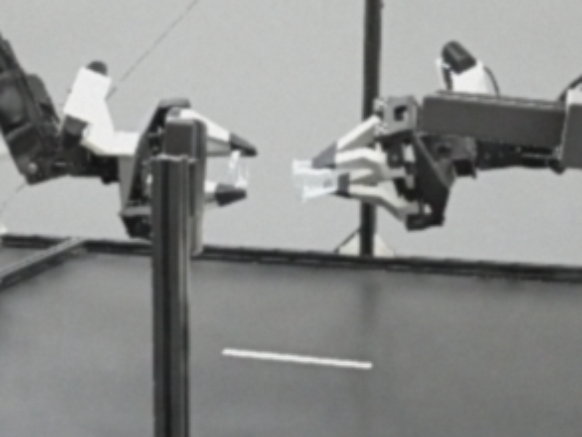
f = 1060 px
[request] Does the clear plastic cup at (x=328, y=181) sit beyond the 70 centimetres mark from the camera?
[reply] Yep.
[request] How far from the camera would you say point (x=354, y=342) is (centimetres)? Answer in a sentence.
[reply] Point (x=354, y=342) is at a depth of 111.1 centimetres.
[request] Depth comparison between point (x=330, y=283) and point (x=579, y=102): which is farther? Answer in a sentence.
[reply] From the camera's viewpoint, the farther of point (x=330, y=283) and point (x=579, y=102) is point (x=330, y=283).
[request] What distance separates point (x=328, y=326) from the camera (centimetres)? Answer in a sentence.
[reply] Point (x=328, y=326) is at a depth of 116.9 centimetres.
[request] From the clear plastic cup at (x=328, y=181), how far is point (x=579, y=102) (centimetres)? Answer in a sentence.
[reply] The Euclidean distance from the clear plastic cup at (x=328, y=181) to point (x=579, y=102) measures 60.6 centimetres.
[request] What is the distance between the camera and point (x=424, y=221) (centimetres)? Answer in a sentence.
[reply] The depth of point (x=424, y=221) is 104.2 centimetres.
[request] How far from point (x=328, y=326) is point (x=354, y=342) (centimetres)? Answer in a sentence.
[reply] The segment joining point (x=354, y=342) and point (x=328, y=326) has a length of 6.4 centimetres.
